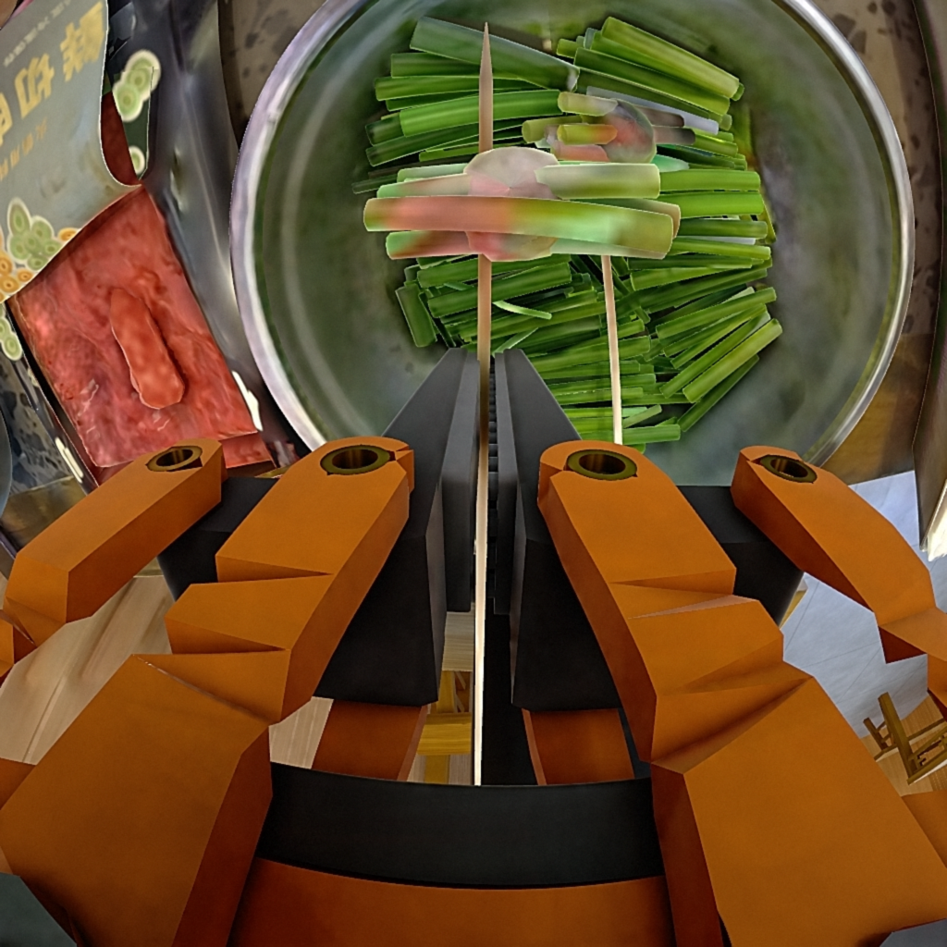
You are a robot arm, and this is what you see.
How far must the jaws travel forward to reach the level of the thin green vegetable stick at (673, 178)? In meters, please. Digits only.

0.048

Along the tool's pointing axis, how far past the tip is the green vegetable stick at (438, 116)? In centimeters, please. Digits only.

3.9

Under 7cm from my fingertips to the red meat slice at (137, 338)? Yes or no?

No

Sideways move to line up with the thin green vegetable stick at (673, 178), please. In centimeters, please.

right 6.0

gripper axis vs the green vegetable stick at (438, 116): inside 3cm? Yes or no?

No

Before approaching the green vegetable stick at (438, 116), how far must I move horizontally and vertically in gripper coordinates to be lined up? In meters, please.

left 0.014 and up 0.076

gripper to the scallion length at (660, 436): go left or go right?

right

